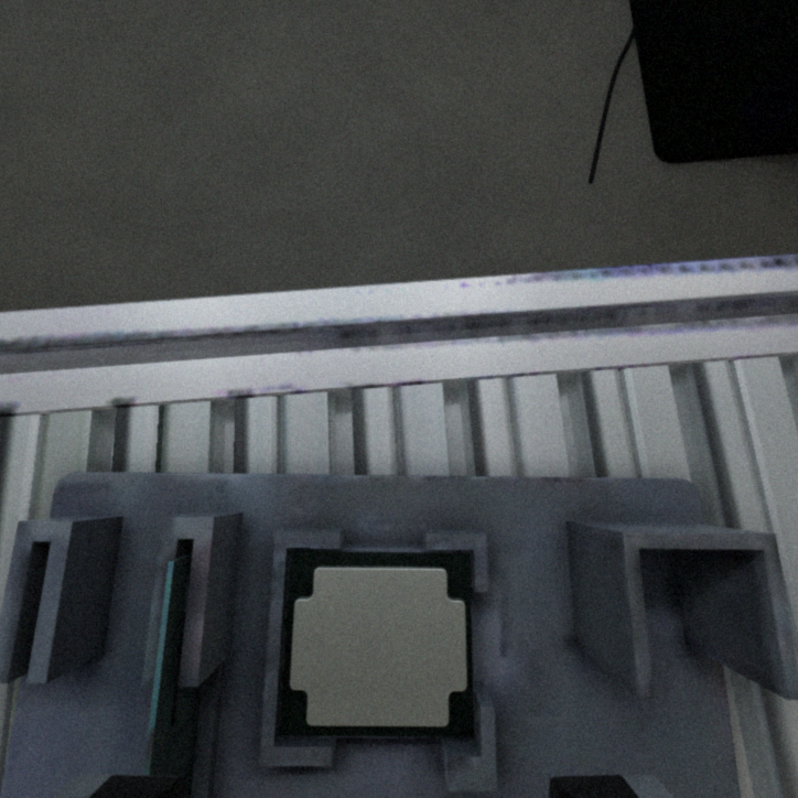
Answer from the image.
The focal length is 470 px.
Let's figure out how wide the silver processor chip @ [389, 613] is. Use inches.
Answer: 2.1in.
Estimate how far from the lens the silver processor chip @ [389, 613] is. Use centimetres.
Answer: 13.3cm.
